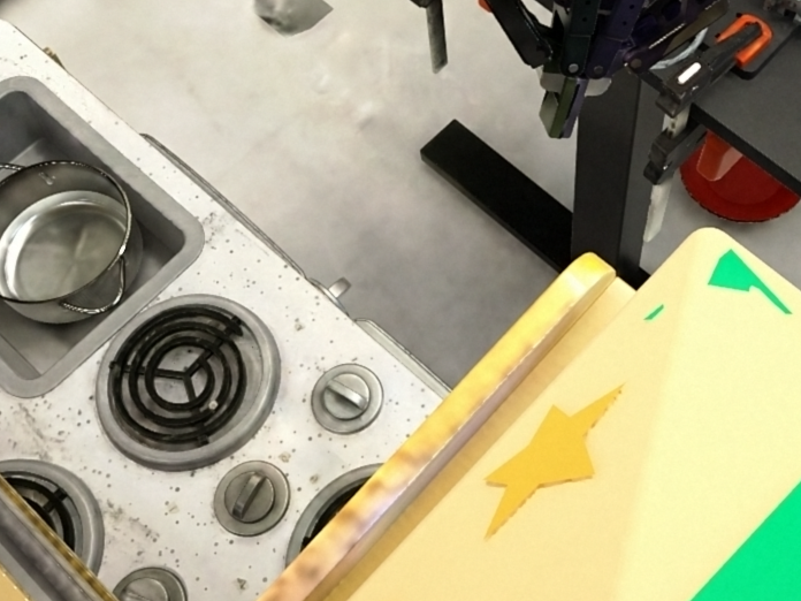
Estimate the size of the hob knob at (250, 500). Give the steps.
True size ≈ 3.6 cm
Edge pixels: (250, 470), (250, 523)
Size in pixels = 523 - 470 = 53 px
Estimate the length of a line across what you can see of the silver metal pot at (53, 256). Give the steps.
True size ≈ 13.4 cm
Edge pixels: (66, 160), (66, 322)
Size in pixels = 322 - 160 = 162 px
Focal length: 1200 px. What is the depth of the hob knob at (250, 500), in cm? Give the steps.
Distance from the camera = focal length · true size / size in pixels = 1200 · 3.6 / 53 = 81.5 cm
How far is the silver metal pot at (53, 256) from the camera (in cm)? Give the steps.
Distance from the camera = focal length · true size / size in pixels = 1200 · 13.4 / 162 = 99.3 cm
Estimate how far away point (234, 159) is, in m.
1.641
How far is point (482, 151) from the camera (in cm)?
161.7
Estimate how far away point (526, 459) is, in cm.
31.1
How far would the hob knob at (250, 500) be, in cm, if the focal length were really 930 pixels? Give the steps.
Distance from the camera = focal length · true size / size in pixels = 930 · 3.6 / 53 = 63.2 cm
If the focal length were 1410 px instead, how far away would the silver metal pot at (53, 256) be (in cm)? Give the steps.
Distance from the camera = focal length · true size / size in pixels = 1410 · 13.4 / 162 = 116.6 cm
